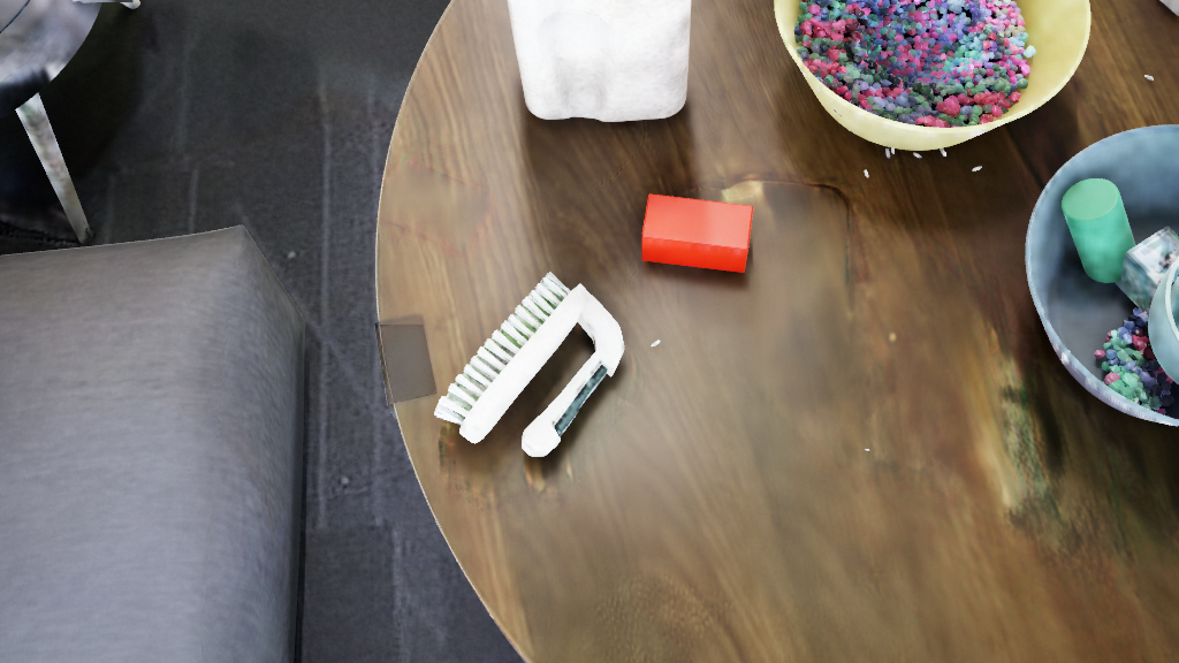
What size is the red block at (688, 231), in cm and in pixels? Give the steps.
Physical span ~ 5.9 cm
Opposite edges: (643, 226), (749, 239)
Apparent span = sqrt((749 - 643)**2 + (239 - 226)**2) = 107 px
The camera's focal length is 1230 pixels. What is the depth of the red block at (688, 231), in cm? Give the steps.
Depth = focal length * physical span / apparent span = 1230 * 5.9 / 107 = 67.8 cm
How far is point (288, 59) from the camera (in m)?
2.114
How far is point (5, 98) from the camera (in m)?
1.588
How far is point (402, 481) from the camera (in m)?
1.793
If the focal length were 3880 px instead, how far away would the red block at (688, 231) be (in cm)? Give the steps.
Depth = focal length * physical span / apparent span = 3880 * 5.9 / 107 = 213.9 cm
